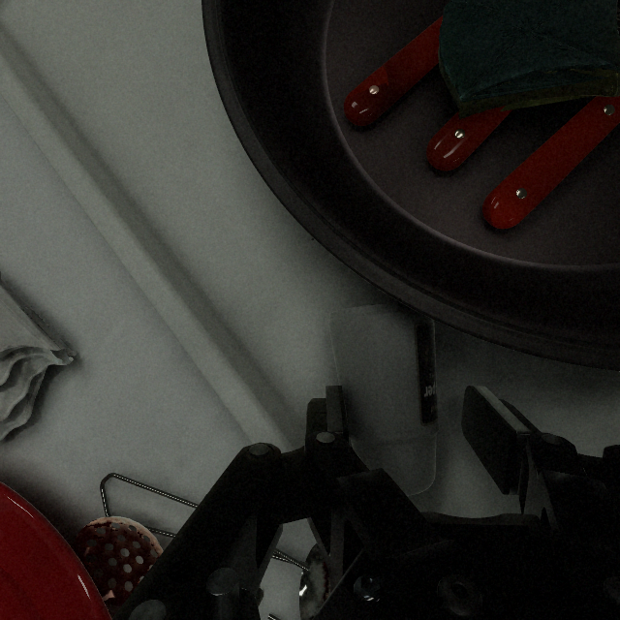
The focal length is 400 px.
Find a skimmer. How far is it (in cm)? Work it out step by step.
Location: (82, 550)
Edges: (80, 530), (141, 577)
Span in pixels = sqrt((141 - 80)**2 + (577 - 530)**2) = 77 px
True span ~ 3.6 cm
Depth = focal length * true span / span in pixels = 400 * 3.6 / 77 = 18.7 cm
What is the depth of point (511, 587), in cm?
7.2
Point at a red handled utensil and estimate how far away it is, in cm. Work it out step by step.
Location: (594, 121)
Edges: (541, 146), (568, 173)
Span in pixels = sqrt((568 - 541)**2 + (173 - 146)**2) = 38 px
True span ~ 1.6 cm
Depth = focal length * true span / span in pixels = 400 * 1.6 / 38 = 16.8 cm
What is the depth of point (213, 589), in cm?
7.0
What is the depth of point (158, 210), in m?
0.212
